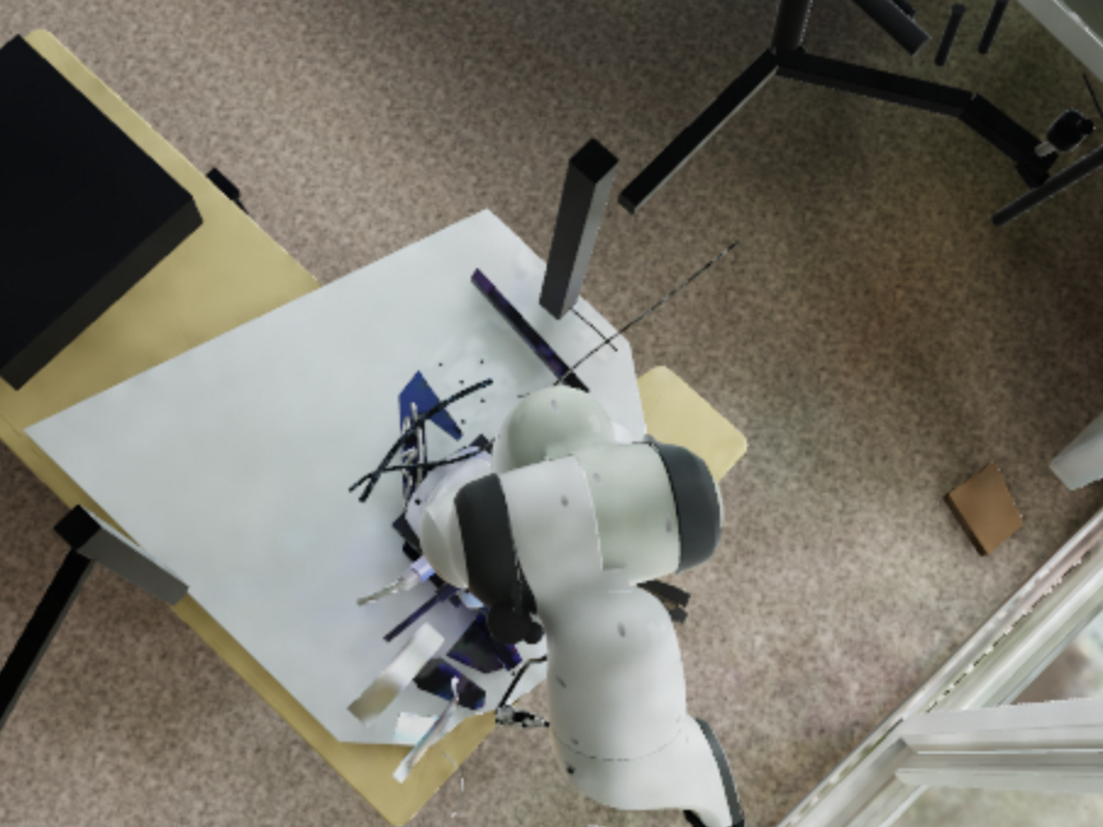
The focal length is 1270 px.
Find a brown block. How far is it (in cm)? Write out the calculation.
Position in the image: (982, 494)
Edge pixels: (966, 478), (1007, 538)
Span in the image = sqrt((1007 - 966)^2 + (538 - 478)^2) = 73 px
Physical span: about 13.7 cm
Depth = focal length * physical span / span in the image = 1270 * 13.7 / 73 = 238.3 cm
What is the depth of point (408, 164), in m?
2.60
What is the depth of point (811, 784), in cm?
235.4
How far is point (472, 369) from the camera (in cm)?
177.0
